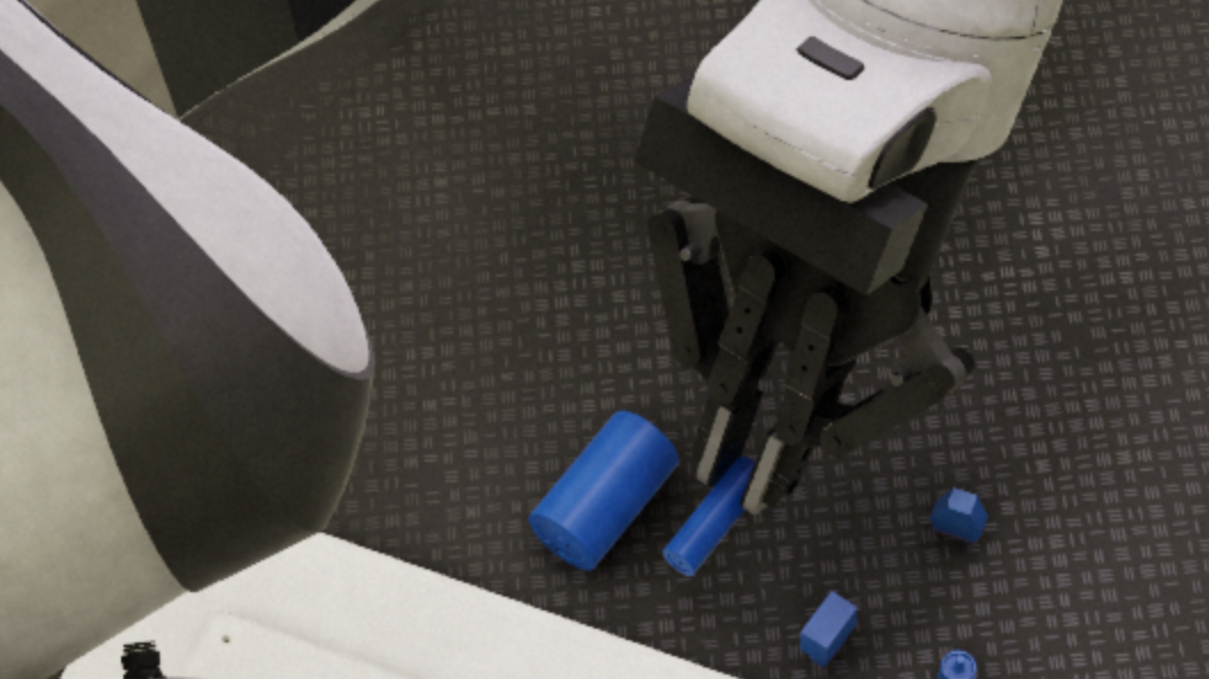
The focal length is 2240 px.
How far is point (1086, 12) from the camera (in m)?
1.019
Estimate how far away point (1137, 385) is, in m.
0.928
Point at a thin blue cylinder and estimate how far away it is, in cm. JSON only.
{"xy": [725, 506], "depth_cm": 84.9}
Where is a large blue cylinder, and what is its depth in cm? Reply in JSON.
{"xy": [595, 499], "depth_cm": 87.7}
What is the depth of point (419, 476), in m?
0.923
